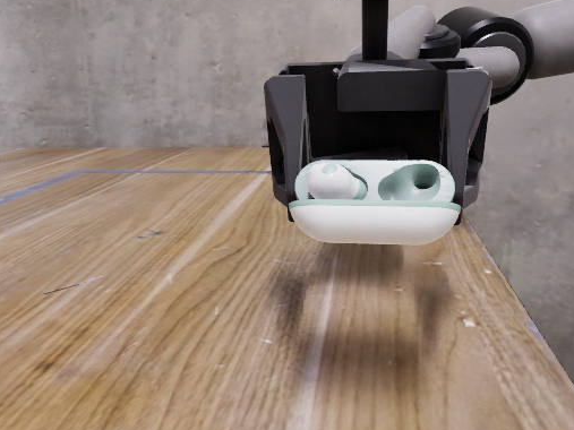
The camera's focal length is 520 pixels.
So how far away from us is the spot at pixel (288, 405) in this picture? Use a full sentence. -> From where the picture was taken, the spot at pixel (288, 405) is about 0.211 meters away.
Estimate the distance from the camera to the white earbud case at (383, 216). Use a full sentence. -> The white earbud case at (383, 216) lies at roughly 0.173 meters from the camera.
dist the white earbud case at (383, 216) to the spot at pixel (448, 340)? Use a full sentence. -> The real-world distance between the white earbud case at (383, 216) and the spot at pixel (448, 340) is approximately 0.115 meters.
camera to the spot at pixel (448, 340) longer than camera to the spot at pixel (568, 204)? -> nope
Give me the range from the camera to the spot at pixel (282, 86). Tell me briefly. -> The spot at pixel (282, 86) sits 0.246 meters from the camera.
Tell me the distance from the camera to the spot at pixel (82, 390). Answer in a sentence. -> The distance between the camera and the spot at pixel (82, 390) comes out to 0.225 meters.
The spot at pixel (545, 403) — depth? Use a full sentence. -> The estimated depth of the spot at pixel (545, 403) from the camera is 0.209 meters.
